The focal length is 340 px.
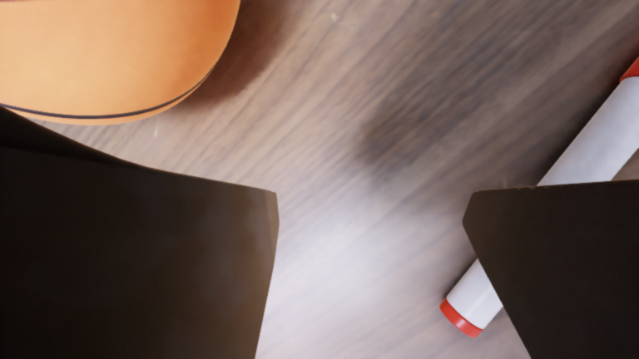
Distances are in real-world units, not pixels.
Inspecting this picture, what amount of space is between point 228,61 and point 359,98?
0.065 metres

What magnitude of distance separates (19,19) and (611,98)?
171 millimetres

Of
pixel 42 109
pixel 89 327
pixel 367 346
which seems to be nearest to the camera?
pixel 89 327

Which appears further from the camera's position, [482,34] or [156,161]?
[156,161]

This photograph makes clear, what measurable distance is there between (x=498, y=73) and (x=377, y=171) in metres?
0.061

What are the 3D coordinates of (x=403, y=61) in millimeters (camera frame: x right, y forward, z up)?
(35, 140, 49)

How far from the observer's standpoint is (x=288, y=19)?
5.96 inches

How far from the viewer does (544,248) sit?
6.1cm

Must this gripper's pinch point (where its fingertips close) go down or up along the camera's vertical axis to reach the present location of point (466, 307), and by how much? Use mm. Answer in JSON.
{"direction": "down", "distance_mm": 39}

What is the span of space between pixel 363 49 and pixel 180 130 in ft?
0.311

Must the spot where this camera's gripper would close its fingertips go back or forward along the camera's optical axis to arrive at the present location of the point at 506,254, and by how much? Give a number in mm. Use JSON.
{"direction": "back", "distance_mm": 18}

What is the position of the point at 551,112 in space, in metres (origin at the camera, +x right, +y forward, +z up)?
(0.089, 0.129, 0.026)

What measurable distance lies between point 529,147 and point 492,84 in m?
0.029

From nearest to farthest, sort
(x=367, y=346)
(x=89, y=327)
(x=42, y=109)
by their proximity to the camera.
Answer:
(x=89, y=327)
(x=42, y=109)
(x=367, y=346)

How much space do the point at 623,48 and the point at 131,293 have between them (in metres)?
0.169

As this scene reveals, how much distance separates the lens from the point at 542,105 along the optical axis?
0.424 ft

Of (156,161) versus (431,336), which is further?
(156,161)

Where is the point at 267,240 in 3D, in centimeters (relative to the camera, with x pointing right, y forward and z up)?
(-1.1, 7.4, -1.3)

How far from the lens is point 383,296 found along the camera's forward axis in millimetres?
144

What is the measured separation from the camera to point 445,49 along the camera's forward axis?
0.137 m

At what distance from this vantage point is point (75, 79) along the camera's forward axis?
0.087 meters

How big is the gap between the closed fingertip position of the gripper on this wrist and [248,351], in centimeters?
4.7

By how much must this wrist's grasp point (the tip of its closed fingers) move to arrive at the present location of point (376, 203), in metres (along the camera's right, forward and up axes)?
(0.010, 0.053, -0.003)

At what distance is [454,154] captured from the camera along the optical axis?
137 mm

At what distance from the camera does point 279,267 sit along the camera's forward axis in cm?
15.4

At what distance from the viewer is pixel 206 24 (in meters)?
0.100

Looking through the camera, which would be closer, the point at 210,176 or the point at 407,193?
the point at 407,193
